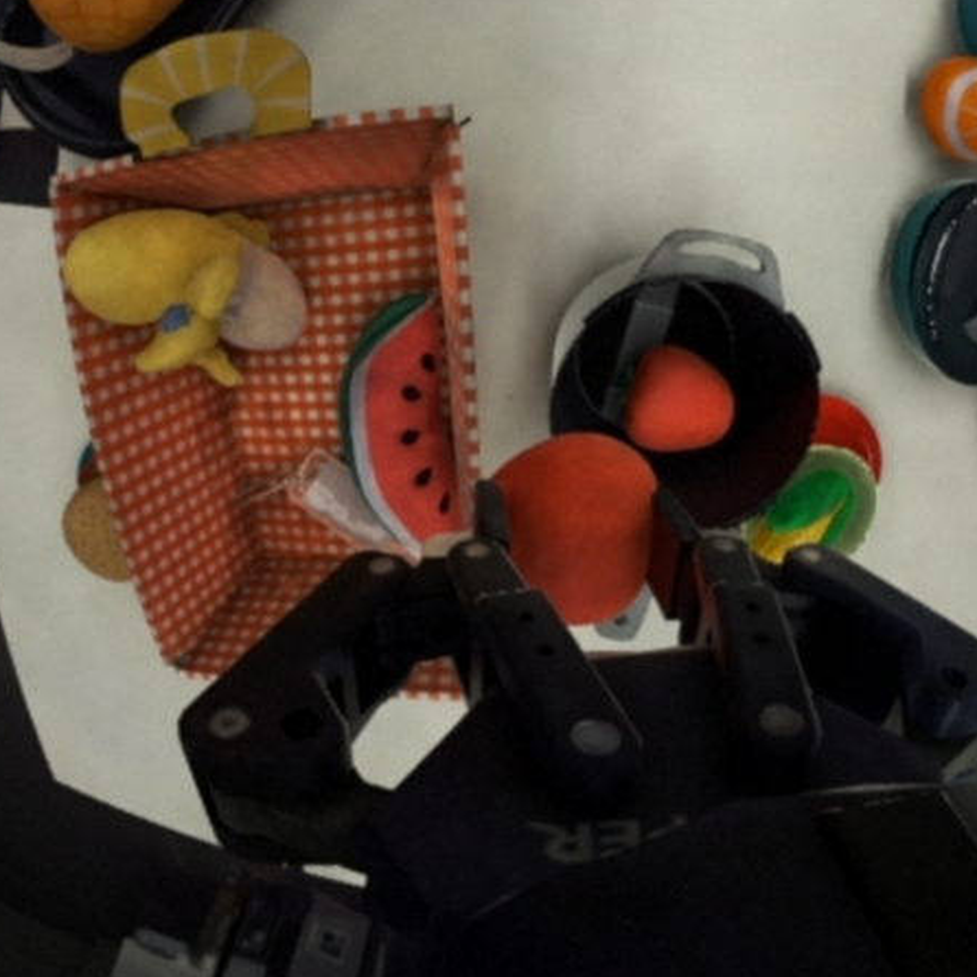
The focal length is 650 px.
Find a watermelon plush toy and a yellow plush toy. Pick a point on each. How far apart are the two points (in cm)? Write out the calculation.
Watermelon plush toy: at (399, 349), depth ≈ 28.6 cm
Yellow plush toy: at (237, 296), depth ≈ 25.9 cm
Gap across the image ≈ 7.0 cm
Depth gap = 28.6 - 25.9 = 2.7 cm
Distance = sqrt(gap across the image^2 + depth gap^2) = sqrt(7.0^2 + 2.7^2) = 7.5 cm
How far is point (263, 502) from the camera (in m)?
0.376
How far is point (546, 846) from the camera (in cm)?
6.3
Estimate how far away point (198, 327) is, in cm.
25.7
